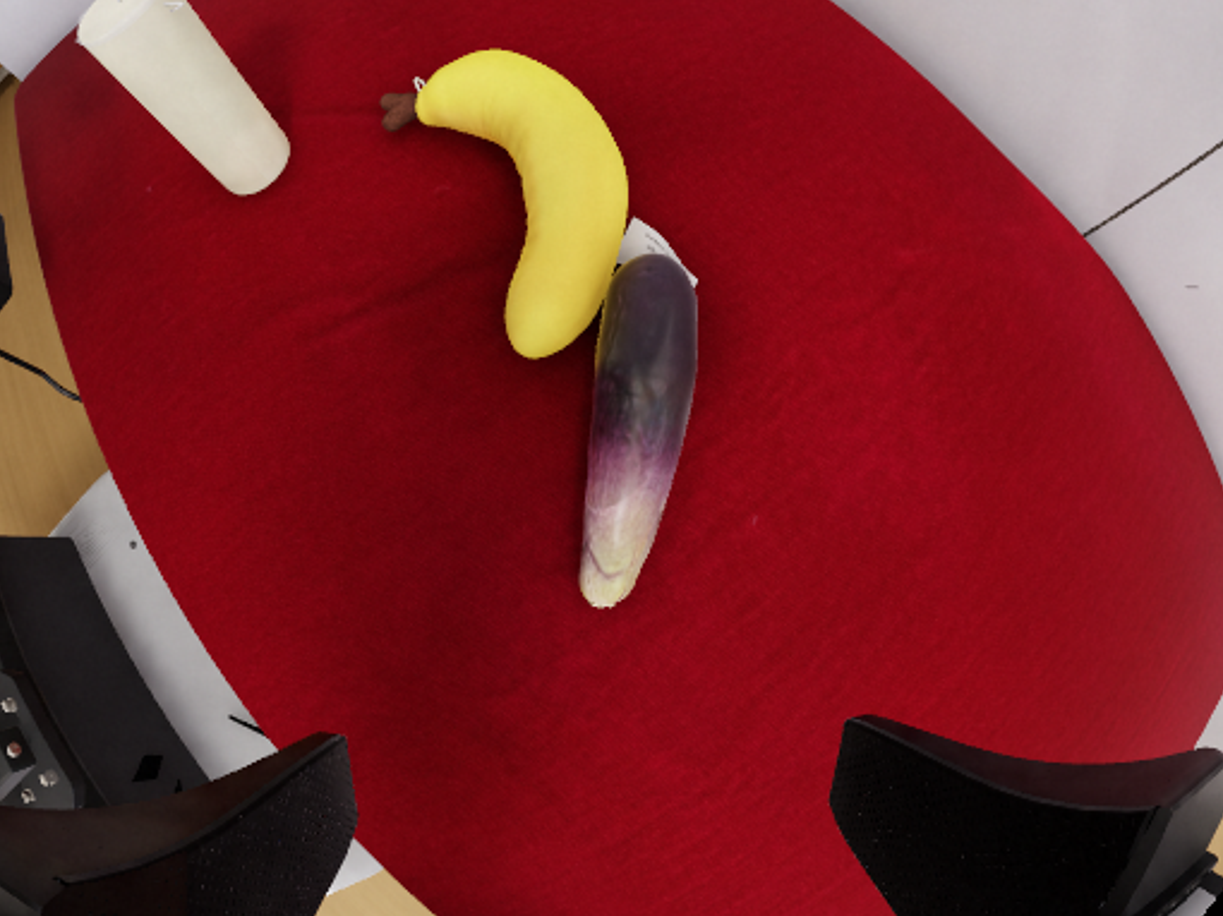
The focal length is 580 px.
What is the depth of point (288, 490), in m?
0.267
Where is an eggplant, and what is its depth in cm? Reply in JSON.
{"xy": [658, 293], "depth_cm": 23.1}
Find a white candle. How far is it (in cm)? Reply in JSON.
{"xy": [248, 147], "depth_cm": 26.9}
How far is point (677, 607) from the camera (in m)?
0.250
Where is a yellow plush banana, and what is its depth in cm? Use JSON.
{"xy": [576, 169], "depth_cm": 24.3}
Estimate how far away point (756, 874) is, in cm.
21.6
